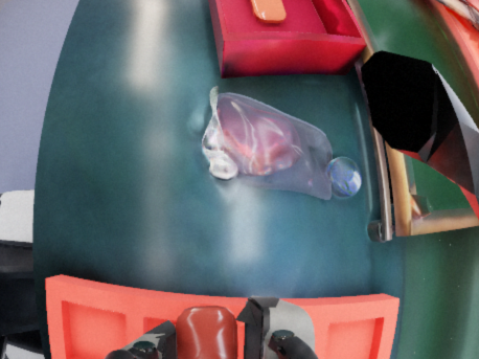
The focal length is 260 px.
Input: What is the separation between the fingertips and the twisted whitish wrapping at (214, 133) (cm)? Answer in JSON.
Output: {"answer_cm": 13.8}
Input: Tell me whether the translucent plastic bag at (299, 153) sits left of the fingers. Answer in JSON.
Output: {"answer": false}
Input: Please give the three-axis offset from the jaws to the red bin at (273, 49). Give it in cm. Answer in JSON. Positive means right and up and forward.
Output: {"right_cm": 5.0, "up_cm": 19.2, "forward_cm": 1.5}
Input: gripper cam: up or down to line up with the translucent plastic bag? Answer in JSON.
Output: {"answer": "up"}
